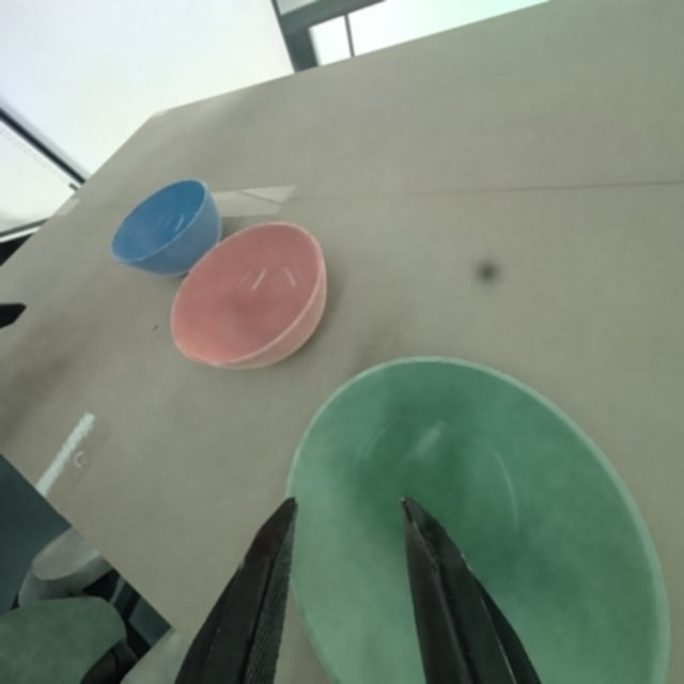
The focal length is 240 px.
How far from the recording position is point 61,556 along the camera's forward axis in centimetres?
32.7

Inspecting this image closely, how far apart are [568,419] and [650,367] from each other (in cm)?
10.3

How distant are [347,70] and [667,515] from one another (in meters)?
0.69

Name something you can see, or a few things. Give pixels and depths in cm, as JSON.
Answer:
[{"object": "pink bowl", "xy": [236, 298], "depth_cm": 24.4}, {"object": "blue bowl", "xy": [176, 218], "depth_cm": 33.5}]

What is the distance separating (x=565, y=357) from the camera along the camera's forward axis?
0.512 ft

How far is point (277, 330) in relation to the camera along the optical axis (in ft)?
0.74

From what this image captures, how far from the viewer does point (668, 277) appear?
15.9 centimetres

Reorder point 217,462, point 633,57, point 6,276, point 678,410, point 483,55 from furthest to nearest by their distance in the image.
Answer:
point 6,276 > point 483,55 > point 633,57 > point 217,462 > point 678,410

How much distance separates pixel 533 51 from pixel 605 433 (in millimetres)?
468

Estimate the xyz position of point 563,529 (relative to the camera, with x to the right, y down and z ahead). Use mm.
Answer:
(98, 83, 106)

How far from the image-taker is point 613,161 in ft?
0.68

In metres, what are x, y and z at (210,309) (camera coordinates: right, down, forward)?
(-0.125, -0.031, 0.228)

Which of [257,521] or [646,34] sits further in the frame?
[646,34]

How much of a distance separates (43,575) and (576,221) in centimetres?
70.6

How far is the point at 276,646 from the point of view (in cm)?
6.1

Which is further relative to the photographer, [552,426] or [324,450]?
[324,450]

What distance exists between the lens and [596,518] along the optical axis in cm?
9.4

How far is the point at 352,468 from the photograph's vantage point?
150 millimetres
